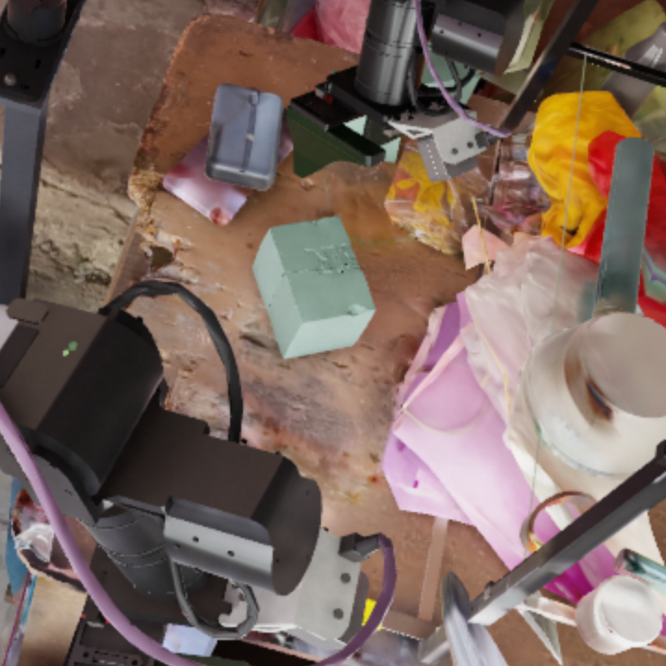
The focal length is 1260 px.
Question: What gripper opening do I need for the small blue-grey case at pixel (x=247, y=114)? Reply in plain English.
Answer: For the small blue-grey case at pixel (x=247, y=114), the width is 8 centimeters.

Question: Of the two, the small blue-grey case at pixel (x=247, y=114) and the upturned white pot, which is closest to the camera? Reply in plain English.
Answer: Measured from the camera, the closer of the small blue-grey case at pixel (x=247, y=114) and the upturned white pot is the upturned white pot.

